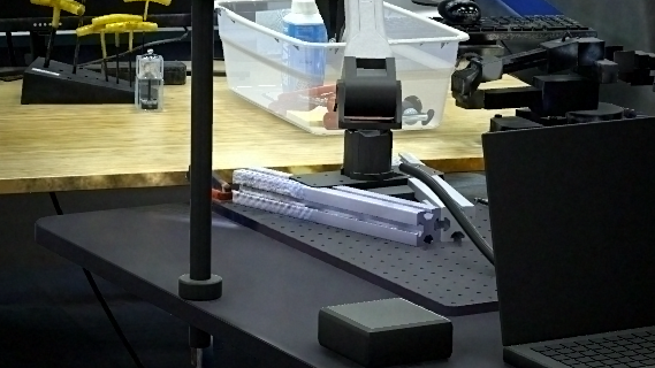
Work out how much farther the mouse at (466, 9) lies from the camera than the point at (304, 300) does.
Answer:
135 centimeters
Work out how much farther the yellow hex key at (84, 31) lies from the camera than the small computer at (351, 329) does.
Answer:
125 centimeters
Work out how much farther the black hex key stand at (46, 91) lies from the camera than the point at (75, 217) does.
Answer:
58 centimeters
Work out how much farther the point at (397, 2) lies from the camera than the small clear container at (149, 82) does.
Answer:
106 centimeters
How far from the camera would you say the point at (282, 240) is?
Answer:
375 centimeters
